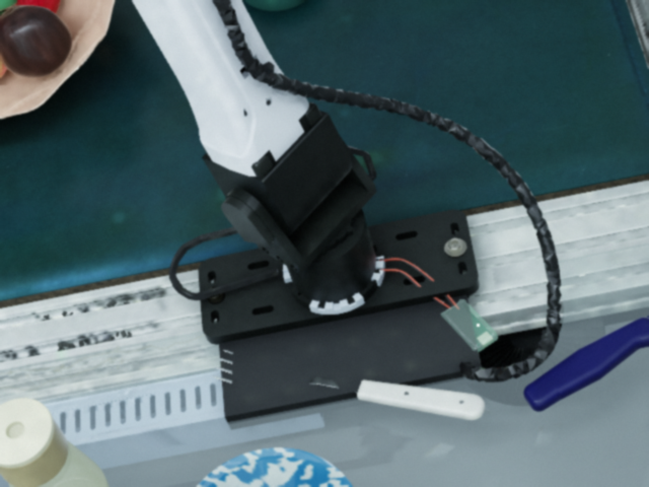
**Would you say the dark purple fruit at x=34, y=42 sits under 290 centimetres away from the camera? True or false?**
true

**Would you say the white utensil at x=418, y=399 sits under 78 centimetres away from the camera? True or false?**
false

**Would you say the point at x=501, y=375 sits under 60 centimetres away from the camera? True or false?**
false

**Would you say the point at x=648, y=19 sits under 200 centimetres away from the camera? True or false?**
true

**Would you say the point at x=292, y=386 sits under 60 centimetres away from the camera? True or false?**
false

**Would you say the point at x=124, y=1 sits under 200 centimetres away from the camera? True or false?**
true

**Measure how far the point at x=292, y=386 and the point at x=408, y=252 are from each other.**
12.9 centimetres

